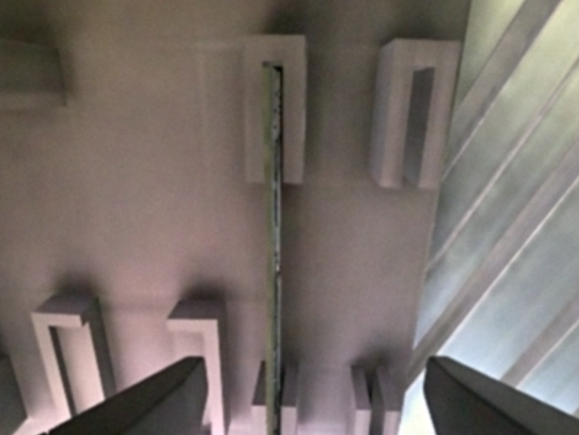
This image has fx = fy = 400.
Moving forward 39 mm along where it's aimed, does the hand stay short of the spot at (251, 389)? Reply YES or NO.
YES
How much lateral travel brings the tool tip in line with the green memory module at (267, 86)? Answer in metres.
0.011 m to the left
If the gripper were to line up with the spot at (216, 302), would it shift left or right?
Left
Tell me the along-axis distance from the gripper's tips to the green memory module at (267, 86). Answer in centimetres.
2.8 cm
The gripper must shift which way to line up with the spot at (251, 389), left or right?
Left
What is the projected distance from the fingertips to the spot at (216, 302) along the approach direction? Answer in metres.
0.056 m
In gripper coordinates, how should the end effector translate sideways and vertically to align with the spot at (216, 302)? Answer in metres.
0.035 m to the left, 0.015 m down
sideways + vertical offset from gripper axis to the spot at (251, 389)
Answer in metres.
0.024 m to the left, 0.056 m down
